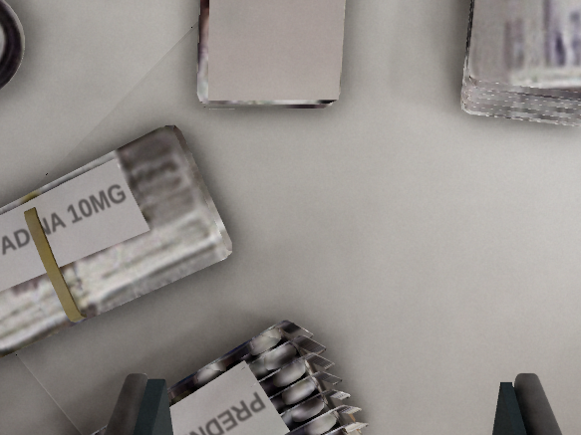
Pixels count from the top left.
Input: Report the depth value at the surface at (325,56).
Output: about 24.2 centimeters
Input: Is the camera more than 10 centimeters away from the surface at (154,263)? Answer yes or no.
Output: yes
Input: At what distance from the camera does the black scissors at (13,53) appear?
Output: about 24.7 centimeters
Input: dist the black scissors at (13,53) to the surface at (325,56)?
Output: about 9.6 centimeters
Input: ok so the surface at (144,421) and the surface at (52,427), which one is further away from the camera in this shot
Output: the surface at (52,427)
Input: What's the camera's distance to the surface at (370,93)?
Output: about 26.2 centimeters
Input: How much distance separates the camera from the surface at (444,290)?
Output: about 26.1 centimeters
